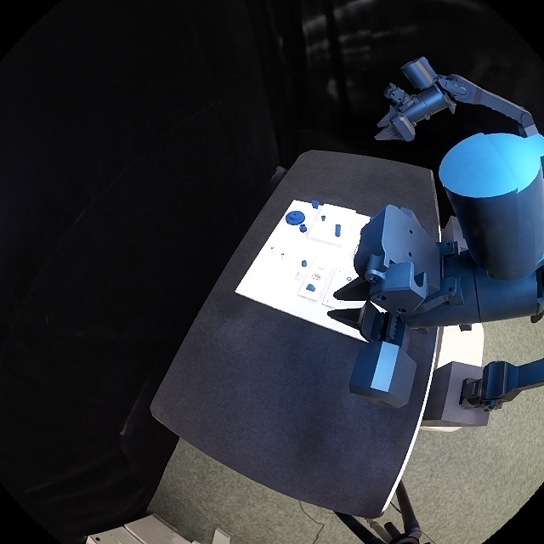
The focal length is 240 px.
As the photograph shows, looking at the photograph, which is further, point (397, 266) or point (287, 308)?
point (287, 308)

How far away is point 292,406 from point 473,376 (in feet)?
1.420

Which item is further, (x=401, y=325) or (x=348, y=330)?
(x=348, y=330)

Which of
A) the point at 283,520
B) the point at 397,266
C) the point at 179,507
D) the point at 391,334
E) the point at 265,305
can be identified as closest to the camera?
the point at 397,266

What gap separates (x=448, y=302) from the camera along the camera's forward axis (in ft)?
0.433

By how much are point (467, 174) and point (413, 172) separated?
933mm

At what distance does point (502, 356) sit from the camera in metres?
0.963

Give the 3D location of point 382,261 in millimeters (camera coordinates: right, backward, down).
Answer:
(62, -123, -6)

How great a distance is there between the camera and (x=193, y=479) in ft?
3.174

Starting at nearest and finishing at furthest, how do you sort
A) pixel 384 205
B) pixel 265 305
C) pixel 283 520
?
pixel 265 305 < pixel 384 205 < pixel 283 520

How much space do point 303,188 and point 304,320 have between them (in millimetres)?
509

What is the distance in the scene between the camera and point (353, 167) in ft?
2.822

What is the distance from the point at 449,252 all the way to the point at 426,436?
54.70 inches

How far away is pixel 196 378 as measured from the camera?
509 millimetres

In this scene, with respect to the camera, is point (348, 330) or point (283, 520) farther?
point (283, 520)

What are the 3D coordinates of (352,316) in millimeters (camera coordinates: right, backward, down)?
(74, -206, 41)

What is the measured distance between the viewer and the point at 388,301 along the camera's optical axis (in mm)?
125

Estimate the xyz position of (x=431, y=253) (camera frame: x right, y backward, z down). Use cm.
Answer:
(11.2, -14.0, -1.3)

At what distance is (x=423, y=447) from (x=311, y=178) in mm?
1484

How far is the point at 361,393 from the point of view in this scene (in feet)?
0.451

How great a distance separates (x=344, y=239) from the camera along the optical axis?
24.95 inches

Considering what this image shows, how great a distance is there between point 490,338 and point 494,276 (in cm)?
170.9

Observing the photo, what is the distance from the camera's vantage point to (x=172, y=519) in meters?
0.790
